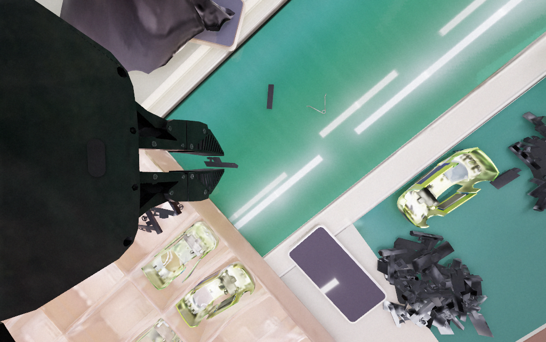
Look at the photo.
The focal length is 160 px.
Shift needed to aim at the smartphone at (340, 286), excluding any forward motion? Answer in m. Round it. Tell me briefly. Move the gripper 0.18 m right and 0.20 m down.
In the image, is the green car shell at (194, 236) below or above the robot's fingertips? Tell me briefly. The green car shell at (194, 236) appears below the robot's fingertips in the image.
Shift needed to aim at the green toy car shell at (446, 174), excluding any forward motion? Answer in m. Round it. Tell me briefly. Move the gripper 0.34 m right and 0.02 m down.
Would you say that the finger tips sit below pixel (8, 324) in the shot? No.
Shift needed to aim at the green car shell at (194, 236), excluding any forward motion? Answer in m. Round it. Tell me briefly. Move the gripper 0.06 m left and 0.12 m down.
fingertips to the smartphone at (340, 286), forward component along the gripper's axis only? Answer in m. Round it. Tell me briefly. That'd be 0.06 m.
